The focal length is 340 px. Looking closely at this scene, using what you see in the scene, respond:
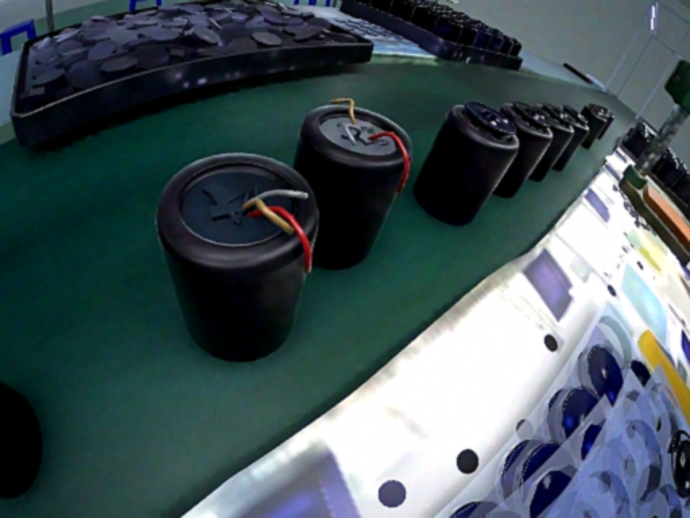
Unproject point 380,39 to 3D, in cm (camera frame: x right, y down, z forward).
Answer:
(6.9, -42.5, 55.4)

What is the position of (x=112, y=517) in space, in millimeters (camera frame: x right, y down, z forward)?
(-107, 119, 95)

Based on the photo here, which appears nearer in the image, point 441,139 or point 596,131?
point 441,139

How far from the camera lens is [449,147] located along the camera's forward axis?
0.232 m

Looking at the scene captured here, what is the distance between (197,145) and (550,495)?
0.348 meters

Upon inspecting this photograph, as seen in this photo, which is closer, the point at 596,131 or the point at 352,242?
the point at 352,242

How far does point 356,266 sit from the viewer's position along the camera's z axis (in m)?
0.223

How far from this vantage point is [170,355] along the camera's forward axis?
15.5 cm

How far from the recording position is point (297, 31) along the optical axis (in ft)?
1.281

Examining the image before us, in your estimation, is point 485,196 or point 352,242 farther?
point 485,196

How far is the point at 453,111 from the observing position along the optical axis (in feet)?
0.750

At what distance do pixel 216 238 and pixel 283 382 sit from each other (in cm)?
8.9

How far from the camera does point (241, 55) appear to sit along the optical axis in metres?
0.301

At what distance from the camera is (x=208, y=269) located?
3.95 inches

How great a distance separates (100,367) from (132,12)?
607 millimetres

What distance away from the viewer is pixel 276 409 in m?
0.153

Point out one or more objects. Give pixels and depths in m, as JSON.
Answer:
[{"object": "black cylinder", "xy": [266, 228], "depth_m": 0.118}, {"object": "clear tray", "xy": [553, 422], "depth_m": 0.134}]

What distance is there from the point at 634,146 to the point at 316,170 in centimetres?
99.6
